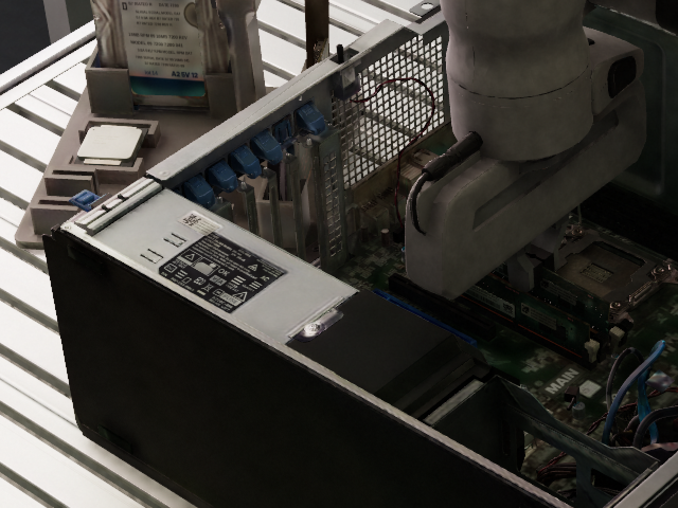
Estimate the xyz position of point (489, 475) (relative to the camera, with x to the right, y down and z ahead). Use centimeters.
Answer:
(7.8, 11.5, 124.0)

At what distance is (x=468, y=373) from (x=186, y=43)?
1.772 feet

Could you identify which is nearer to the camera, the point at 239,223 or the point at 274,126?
the point at 274,126

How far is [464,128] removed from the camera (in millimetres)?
1460

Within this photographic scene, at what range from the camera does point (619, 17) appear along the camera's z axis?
159.7cm

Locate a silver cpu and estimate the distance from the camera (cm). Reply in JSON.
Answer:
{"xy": [120, 143], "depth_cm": 176.6}

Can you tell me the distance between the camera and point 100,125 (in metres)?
1.80

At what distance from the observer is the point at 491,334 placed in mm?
1553

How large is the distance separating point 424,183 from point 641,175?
283 millimetres

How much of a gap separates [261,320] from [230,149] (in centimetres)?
19.9

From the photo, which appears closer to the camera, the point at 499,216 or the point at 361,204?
the point at 499,216

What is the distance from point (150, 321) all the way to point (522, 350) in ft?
0.88

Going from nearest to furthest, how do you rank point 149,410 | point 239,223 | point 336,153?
point 149,410 → point 336,153 → point 239,223

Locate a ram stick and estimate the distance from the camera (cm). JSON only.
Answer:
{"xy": [570, 333], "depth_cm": 152.6}

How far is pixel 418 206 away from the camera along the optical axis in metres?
1.43

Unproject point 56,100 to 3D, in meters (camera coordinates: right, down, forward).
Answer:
(-0.220, -0.120, 1.859)

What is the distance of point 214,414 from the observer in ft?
4.62

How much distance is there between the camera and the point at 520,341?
155.3 centimetres

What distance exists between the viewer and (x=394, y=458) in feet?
4.25
